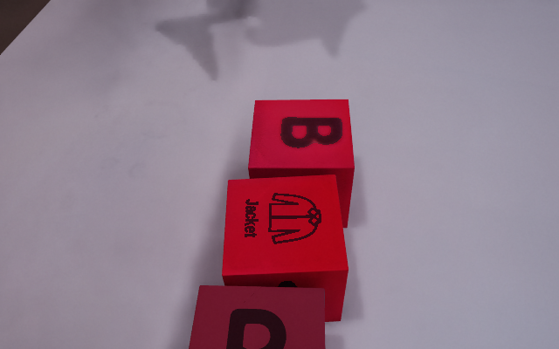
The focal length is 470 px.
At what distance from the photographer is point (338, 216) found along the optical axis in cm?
20.2

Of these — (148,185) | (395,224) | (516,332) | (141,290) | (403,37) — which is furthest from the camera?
(403,37)

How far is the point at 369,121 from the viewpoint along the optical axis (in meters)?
0.31

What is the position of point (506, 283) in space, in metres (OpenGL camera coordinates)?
(0.113, -0.055, -0.233)

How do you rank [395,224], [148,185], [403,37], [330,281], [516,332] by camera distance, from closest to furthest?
[330,281] < [516,332] < [395,224] < [148,185] < [403,37]

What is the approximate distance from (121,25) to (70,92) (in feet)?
0.30

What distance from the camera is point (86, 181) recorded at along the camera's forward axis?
28.8 cm

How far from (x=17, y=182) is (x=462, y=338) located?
267mm

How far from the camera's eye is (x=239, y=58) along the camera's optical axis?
0.37 m

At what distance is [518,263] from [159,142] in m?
0.22

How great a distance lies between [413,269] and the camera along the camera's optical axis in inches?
9.47

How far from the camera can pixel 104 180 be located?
0.29 m

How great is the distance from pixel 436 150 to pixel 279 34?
0.551 ft

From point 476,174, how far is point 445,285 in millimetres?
81

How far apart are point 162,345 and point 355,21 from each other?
0.30 meters

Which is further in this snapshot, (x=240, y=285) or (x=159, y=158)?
(x=159, y=158)

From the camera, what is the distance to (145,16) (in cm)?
41.3

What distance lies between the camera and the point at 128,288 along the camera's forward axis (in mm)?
240

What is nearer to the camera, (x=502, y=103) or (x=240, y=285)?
(x=240, y=285)

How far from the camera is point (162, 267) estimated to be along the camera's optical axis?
9.72 inches

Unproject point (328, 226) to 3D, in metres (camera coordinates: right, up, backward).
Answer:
(0.021, -0.022, -0.199)

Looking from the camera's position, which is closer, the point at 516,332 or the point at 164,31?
the point at 516,332

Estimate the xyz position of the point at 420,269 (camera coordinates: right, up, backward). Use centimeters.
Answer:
(7.3, -4.9, -24.0)
